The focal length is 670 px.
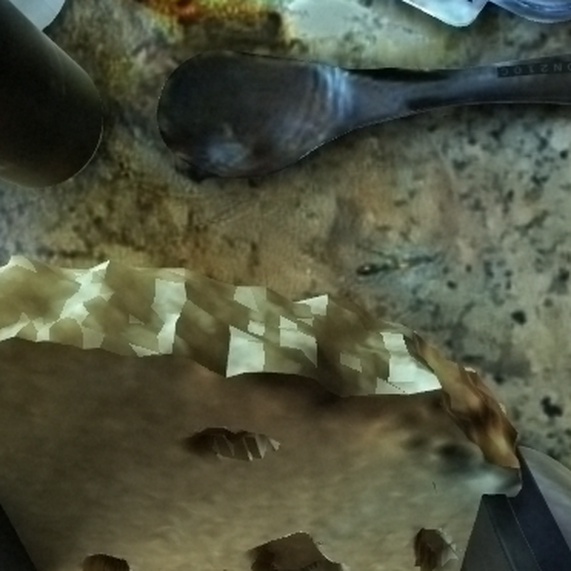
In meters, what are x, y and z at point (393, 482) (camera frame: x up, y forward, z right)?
(-0.023, 0.077, 0.013)

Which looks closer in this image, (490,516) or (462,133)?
(490,516)

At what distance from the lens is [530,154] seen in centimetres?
33.0

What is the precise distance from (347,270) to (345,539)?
0.850 ft

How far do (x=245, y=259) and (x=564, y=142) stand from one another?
16.6 cm

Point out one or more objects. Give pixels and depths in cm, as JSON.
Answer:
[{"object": "dark grey utensil", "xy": [233, 119], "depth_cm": 35.1}]

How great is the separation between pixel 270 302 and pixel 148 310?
0.01 metres

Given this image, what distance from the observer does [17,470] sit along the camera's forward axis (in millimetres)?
76

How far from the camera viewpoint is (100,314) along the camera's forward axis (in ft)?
0.22

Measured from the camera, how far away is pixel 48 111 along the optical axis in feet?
0.99

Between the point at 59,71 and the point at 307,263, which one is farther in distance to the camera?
the point at 307,263

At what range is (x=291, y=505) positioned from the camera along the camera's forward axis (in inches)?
3.15

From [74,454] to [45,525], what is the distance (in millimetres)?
17

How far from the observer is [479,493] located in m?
0.08

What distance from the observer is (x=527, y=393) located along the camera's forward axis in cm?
32.2

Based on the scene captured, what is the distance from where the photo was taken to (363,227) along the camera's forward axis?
0.34m

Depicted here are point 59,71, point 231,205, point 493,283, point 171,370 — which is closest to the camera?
point 171,370

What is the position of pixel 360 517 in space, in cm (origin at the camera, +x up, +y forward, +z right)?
(-2.9, 8.2, 0.9)
